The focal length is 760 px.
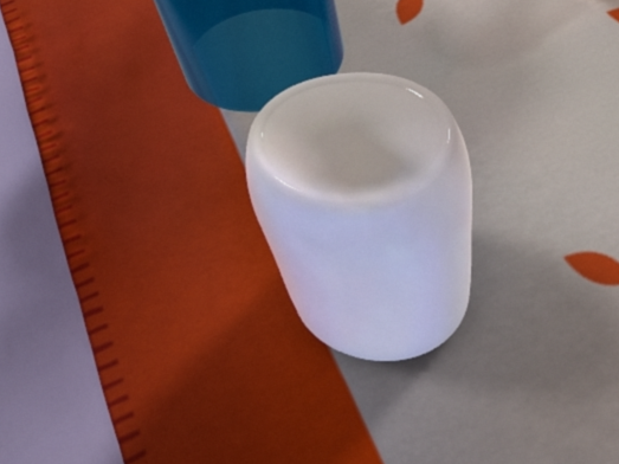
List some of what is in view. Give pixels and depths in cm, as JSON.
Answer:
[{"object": "white plastic cup", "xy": [397, 227], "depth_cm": 19.0}]

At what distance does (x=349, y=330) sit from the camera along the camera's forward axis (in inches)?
9.57

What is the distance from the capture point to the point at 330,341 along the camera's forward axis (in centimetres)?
26.0

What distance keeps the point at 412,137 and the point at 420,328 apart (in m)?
0.07

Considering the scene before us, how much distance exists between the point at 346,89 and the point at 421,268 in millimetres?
52

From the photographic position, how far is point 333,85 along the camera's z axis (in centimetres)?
20.7

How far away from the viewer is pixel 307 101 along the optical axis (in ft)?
0.68

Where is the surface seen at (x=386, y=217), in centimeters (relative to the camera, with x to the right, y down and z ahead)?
(1.9, -0.4, 18.8)

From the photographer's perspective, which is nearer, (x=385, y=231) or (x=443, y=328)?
(x=385, y=231)

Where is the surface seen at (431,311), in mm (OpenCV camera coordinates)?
(37, 24, 234)

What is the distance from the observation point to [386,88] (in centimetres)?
20.3

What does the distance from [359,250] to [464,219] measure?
1.27 inches

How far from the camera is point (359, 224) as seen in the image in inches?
7.46

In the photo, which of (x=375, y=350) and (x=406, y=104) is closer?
(x=406, y=104)

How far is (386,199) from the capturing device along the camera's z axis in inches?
7.30

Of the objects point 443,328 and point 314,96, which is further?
point 443,328

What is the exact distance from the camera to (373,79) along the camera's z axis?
205 mm
